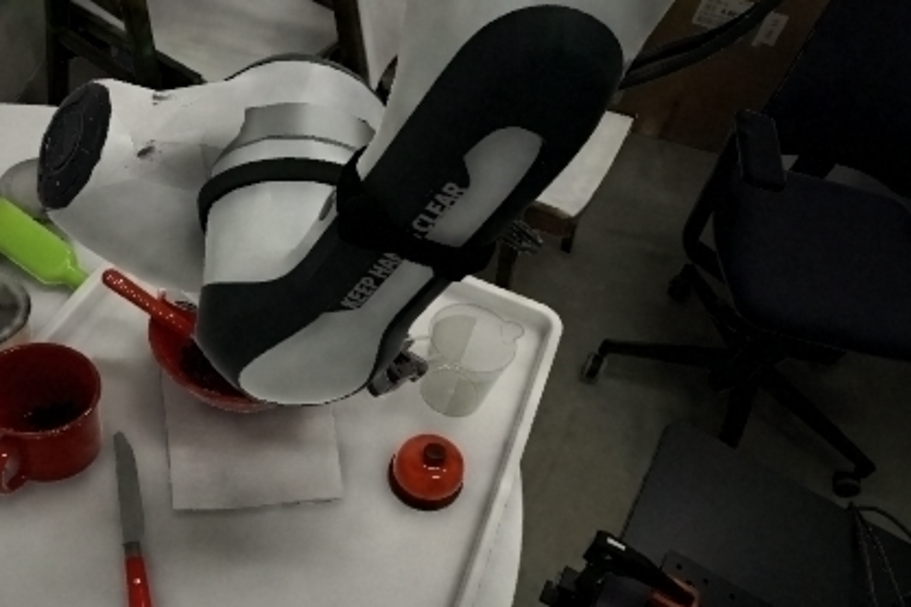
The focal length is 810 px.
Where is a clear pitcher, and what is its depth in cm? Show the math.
Location: (453, 376)
Endpoints: (425, 401), (485, 308)
Size in pixels = sqrt((485 - 425)^2 + (401 - 308)^2) = 111 px
Actual size: about 10.4 cm
Distance from the camera = focal length * actual size / size in pixels = 810 * 10.4 / 111 = 75.9 cm
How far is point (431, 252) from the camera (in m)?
0.31
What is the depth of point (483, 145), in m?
0.28
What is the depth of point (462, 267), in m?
0.32
